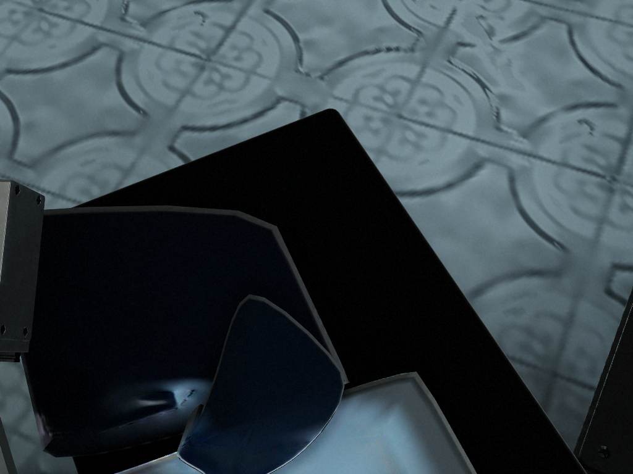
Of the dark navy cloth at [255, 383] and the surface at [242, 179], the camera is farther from the surface at [242, 179].
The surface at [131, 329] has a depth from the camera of 23.5 inches.
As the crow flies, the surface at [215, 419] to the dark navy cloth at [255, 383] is 1.2 inches.
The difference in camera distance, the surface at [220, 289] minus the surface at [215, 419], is 4.4 inches.
